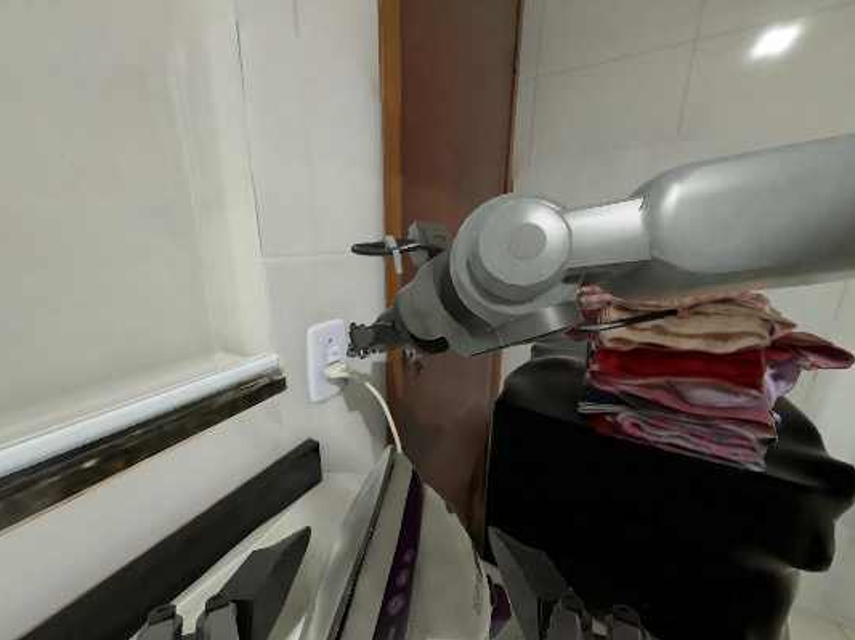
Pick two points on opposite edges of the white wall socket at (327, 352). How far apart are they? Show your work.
Physical size ≈ 12.1 cm
Endpoints: (327, 320), (327, 397)
Apparent size = 397 - 320 = 77 px
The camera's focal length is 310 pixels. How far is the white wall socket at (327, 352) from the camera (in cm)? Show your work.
Distance from the camera = focal length * physical size / apparent size = 310 * 12.1 / 77 = 48.7 cm
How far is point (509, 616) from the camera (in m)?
0.20
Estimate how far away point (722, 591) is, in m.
0.33
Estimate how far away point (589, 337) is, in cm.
35.4
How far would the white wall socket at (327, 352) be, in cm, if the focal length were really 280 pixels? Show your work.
Distance from the camera = focal length * physical size / apparent size = 280 * 12.1 / 77 = 44.0 cm
